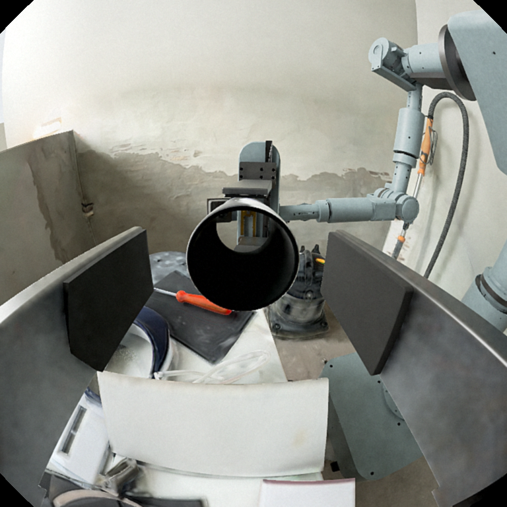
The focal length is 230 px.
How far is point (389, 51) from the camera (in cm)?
31.6
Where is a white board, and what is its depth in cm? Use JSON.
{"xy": [167, 431], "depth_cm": 19.3}
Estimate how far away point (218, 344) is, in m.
0.358
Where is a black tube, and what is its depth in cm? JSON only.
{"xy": [265, 270], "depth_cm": 13.9}
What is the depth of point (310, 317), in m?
1.207
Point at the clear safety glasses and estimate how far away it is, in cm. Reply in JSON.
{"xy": [264, 354], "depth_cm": 31.9}
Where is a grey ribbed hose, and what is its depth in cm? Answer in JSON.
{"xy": [459, 184], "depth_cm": 90.5}
